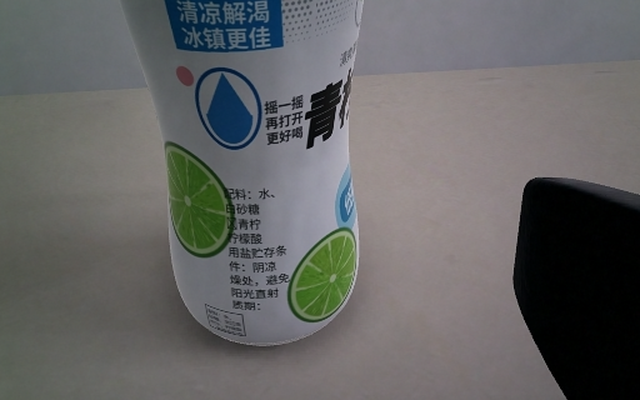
Comparing pixel (x=314, y=374) and pixel (x=296, y=131), the smaller distance from the camera belongs to pixel (x=296, y=131).
Comparing pixel (x=246, y=70) and pixel (x=103, y=323), the smaller distance from the camera belongs to pixel (x=246, y=70).
Comparing pixel (x=315, y=325) and pixel (x=354, y=168), the smaller distance from the camera belongs to pixel (x=315, y=325).
The depth of pixel (x=46, y=283) is 9in.
Pixel (x=354, y=168) and pixel (x=103, y=323) are 6in apart.
